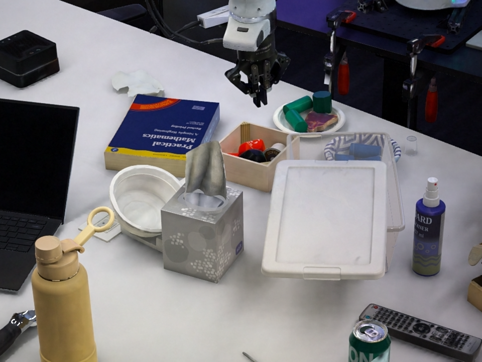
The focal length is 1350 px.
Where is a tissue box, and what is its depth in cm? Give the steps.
Location: (194, 230)
Edge pixels: (161, 233), (243, 232)
Apparent span = √((243 - 161)² + (233 - 232)²) = 82 px
Real span ≈ 15.6 cm
Distance = focal length · real span / apparent span = 1350 · 15.6 / 82 = 256.8 cm
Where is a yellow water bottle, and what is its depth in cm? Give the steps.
Location: (61, 324)
Edge pixels: (36, 317), (91, 311)
Apparent span = √((91 - 36)² + (317 - 311)²) = 55 px
Real span ≈ 8.8 cm
Distance = focal length · real span / apparent span = 1350 · 8.8 / 55 = 216.0 cm
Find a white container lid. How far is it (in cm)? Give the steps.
Location: (350, 235)
Edge pixels: (267, 218), (387, 221)
Apparent span = √((387 - 267)² + (221 - 218)²) = 120 px
Real span ≈ 20.5 cm
Distance = focal length · real span / apparent span = 1350 · 20.5 / 120 = 230.6 cm
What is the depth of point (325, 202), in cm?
238.0
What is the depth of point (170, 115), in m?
2.824
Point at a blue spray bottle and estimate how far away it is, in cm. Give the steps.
Location: (431, 252)
Edge pixels: (414, 230), (443, 232)
Apparent span = √((443 - 414)² + (232 - 230)²) = 29 px
Real span ≈ 5.0 cm
Distance = focal length · real span / apparent span = 1350 · 5.0 / 29 = 232.8 cm
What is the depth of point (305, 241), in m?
2.291
